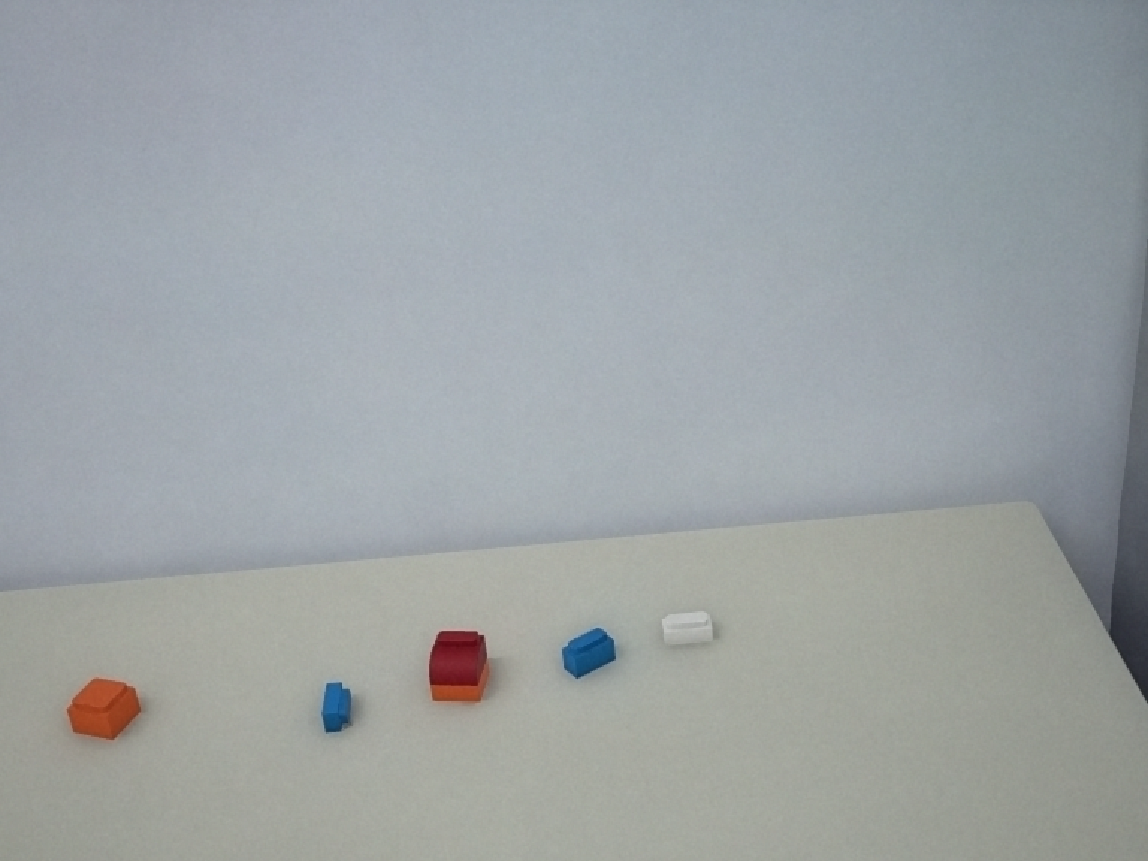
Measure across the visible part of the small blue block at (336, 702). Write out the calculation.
Actual size ≈ 3.2 cm
Opposite edges: (336, 683), (336, 732)
Apparent size = 732 - 683 = 49 px
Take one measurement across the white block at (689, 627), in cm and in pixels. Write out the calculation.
Actual size ≈ 3.2 cm
Opposite edges: (662, 630), (711, 626)
Apparent size = sqrt((711 - 662)^2 + (630 - 626)^2) = 49 px
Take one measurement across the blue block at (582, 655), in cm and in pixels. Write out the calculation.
Actual size ≈ 3.6 cm
Opposite edges: (563, 665), (614, 639)
Apparent size = sqrt((614 - 563)^2 + (665 - 639)^2) = 57 px
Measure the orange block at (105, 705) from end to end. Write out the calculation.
Actual size ≈ 4.2 cm
Opposite edges: (80, 733), (126, 684)
Apparent size = sqrt((126 - 80)^2 + (733 - 684)^2) = 67 px
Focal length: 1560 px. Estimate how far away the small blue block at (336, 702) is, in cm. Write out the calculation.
Distance from the camera = focal length * actual size / apparent size = 1560 * 3.2 / 49 = 101.9 cm
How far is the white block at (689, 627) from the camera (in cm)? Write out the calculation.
Distance from the camera = focal length * actual size / apparent size = 1560 * 3.2 / 49 = 101.9 cm
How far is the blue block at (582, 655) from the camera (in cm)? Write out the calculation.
Distance from the camera = focal length * actual size / apparent size = 1560 * 3.6 / 57 = 98.5 cm
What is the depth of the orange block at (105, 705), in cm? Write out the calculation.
Distance from the camera = focal length * actual size / apparent size = 1560 * 4.2 / 67 = 97.8 cm
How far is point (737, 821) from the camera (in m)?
0.866
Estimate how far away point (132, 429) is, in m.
1.102
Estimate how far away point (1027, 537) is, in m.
1.091
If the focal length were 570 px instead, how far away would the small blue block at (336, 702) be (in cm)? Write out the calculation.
Distance from the camera = focal length * actual size / apparent size = 570 * 3.2 / 49 = 37.2 cm
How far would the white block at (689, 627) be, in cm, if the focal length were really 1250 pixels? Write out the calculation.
Distance from the camera = focal length * actual size / apparent size = 1250 * 3.2 / 49 = 81.6 cm
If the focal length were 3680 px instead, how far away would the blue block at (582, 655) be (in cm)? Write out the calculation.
Distance from the camera = focal length * actual size / apparent size = 3680 * 3.6 / 57 = 232.4 cm
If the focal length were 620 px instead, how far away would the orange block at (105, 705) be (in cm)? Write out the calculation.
Distance from the camera = focal length * actual size / apparent size = 620 * 4.2 / 67 = 38.9 cm
